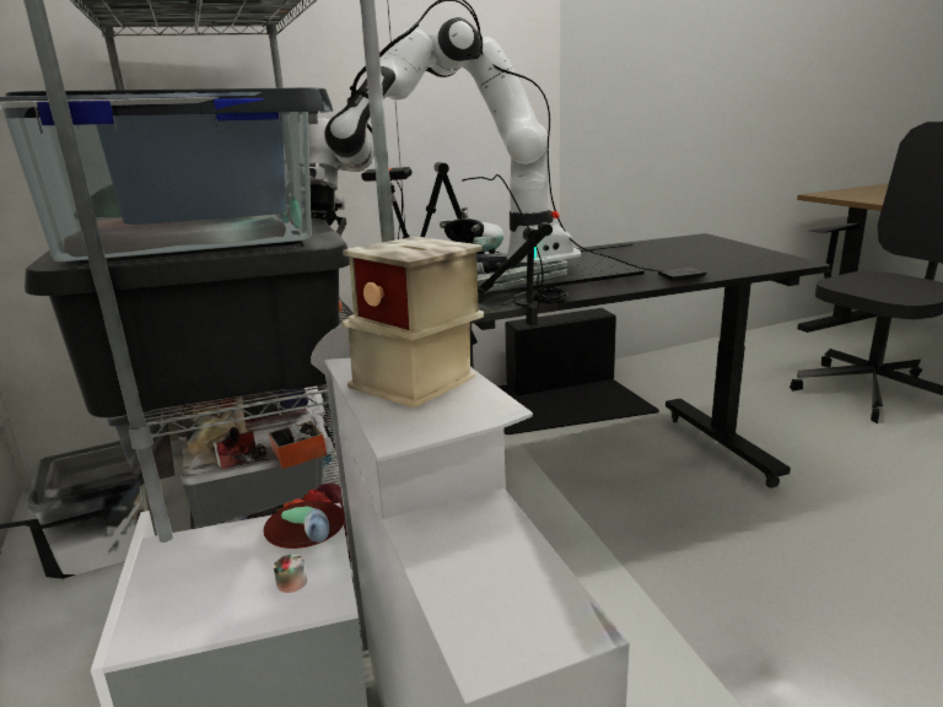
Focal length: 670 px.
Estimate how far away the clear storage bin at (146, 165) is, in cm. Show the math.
True span ≈ 27.2 cm
Edges: (192, 97), (195, 252)
Apparent span = √((195 − 192)² + (252 − 97)²) = 155 px
Distance from the camera = focal length × true span ÷ apparent span = 670 × 27.2 ÷ 155 = 117.6 cm
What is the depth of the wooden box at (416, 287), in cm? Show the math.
True span ≈ 20.6 cm
Edges: (352, 293), (477, 282)
Apparent span = √((477 − 352)² + (293 − 282)²) = 125 px
Distance from the camera = focal length × true span ÷ apparent span = 670 × 20.6 ÷ 125 = 110.4 cm
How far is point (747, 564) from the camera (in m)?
1.936
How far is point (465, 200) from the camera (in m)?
2.871
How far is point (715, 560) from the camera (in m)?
1.957
